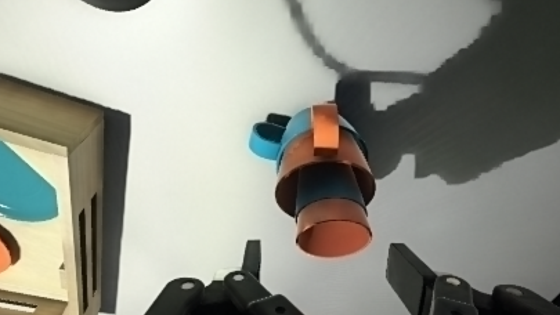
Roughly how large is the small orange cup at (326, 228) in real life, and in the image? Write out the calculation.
Real size ≈ 3.7 cm
Opposite edges: (297, 228), (370, 228)
Apparent size = 370 − 297 = 73 px
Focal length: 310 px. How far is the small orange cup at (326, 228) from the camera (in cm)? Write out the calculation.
Depth = focal length × real size ÷ apparent size = 310 × 3.7 ÷ 73 = 15.7 cm
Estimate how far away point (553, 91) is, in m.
0.206
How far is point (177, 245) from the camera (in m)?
0.309
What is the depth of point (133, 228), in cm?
29.4
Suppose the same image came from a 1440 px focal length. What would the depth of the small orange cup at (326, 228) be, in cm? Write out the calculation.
Depth = focal length × real size ÷ apparent size = 1440 × 3.7 ÷ 73 = 73.0 cm
